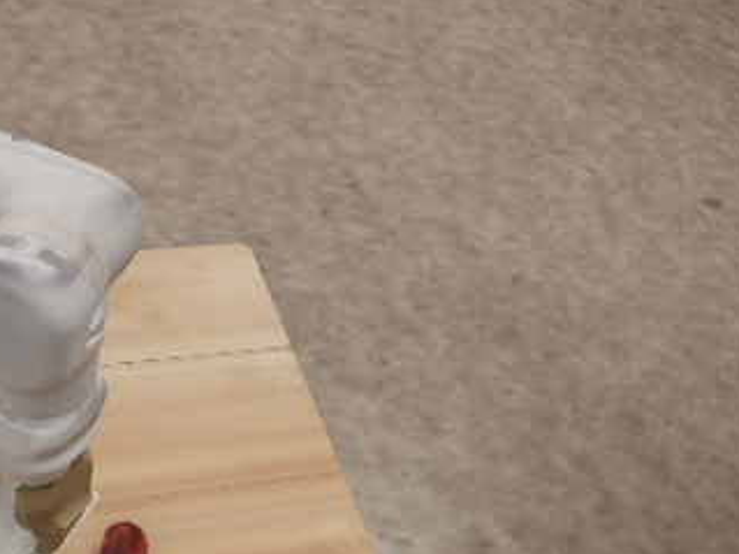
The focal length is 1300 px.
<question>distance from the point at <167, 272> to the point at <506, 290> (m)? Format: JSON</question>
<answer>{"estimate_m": 0.90}</answer>
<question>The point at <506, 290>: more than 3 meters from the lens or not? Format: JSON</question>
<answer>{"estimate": false}</answer>
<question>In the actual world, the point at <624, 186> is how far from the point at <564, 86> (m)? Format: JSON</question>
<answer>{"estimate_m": 0.29}</answer>
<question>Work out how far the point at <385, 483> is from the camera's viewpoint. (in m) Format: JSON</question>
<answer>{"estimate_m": 1.75}</answer>
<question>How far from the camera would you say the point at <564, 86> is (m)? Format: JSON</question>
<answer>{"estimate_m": 2.56}</answer>
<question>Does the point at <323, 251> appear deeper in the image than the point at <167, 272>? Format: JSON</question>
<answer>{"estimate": true}</answer>
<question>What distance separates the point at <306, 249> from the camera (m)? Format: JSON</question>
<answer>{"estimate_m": 2.05}</answer>
